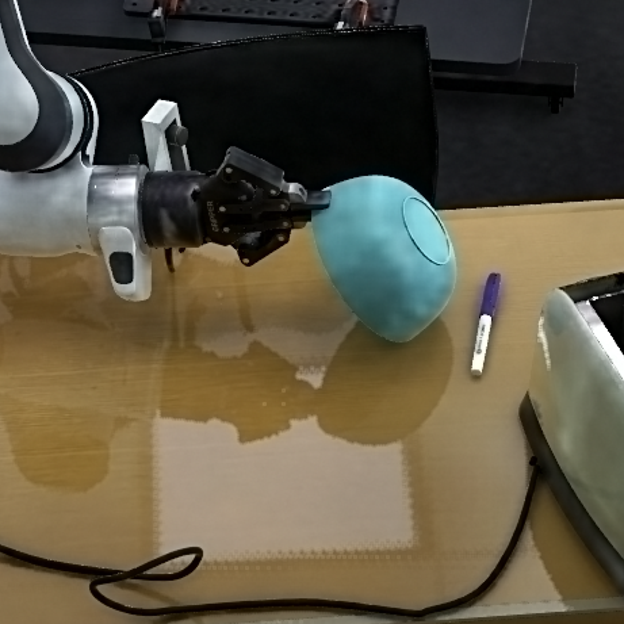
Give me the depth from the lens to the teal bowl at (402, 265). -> About 2.17 m
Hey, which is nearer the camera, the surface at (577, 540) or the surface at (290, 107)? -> The surface at (577, 540)
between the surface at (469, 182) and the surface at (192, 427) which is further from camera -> The surface at (469, 182)
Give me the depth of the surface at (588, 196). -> About 3.67 m
